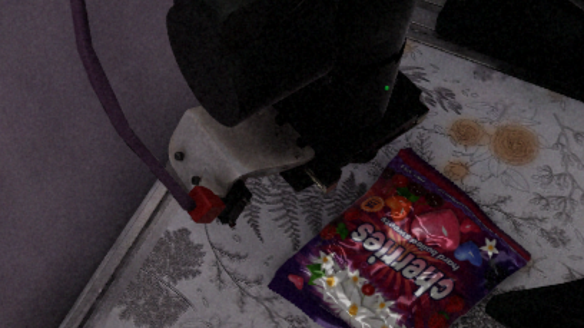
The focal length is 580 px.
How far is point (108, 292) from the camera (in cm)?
51.4
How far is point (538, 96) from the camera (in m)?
0.515
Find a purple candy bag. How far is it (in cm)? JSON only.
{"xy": [404, 277], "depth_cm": 43.5}
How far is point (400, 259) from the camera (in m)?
0.443
